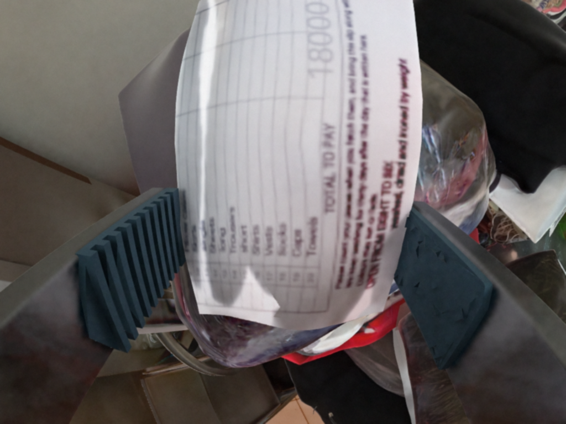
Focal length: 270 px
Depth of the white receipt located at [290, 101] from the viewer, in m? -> 0.061m
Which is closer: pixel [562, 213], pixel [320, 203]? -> Pixel [320, 203]
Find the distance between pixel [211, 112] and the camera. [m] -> 0.070m
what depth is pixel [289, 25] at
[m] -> 0.062m
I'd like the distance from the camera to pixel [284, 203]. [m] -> 0.064m
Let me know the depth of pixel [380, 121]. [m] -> 0.060m
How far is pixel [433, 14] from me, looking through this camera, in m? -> 0.202m
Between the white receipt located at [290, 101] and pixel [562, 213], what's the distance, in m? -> 0.401m
